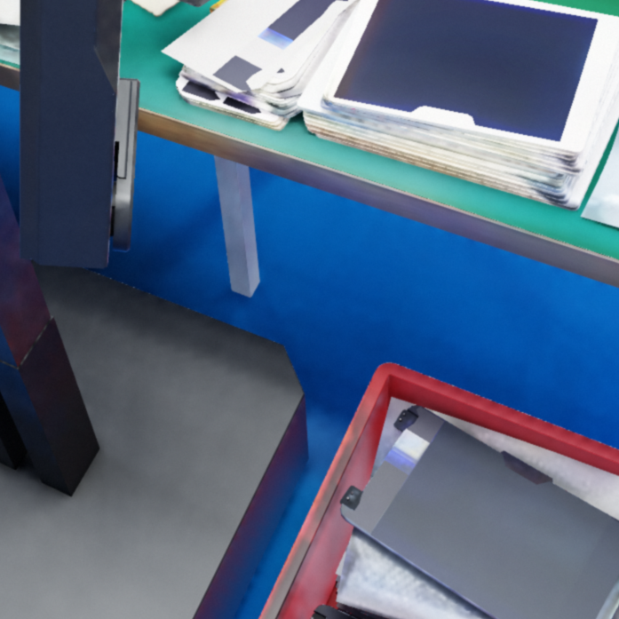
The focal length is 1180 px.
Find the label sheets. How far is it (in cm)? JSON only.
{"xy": [285, 80], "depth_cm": 130.2}
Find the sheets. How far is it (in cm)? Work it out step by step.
Location: (498, 89)
Edges: (350, 29), (614, 102)
Apparent size = sqrt((614 - 350)**2 + (102 - 29)**2) = 274 px
Real size ~ 28.8 cm
Depth = focal length * real size / apparent size = 1180 * 28.8 / 274 = 124.0 cm
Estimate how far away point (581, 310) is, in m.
2.018
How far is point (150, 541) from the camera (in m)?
1.587
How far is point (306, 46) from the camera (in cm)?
133.3
